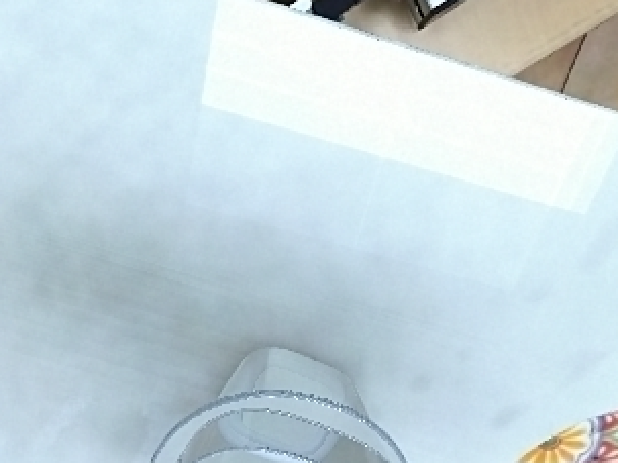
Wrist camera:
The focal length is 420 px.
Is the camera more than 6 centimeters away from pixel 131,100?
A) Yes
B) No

A

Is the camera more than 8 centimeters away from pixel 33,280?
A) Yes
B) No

A

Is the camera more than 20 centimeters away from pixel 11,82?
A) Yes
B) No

B

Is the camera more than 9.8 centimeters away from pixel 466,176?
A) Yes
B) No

A

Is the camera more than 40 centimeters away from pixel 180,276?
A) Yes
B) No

B

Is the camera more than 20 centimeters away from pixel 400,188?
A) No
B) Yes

A

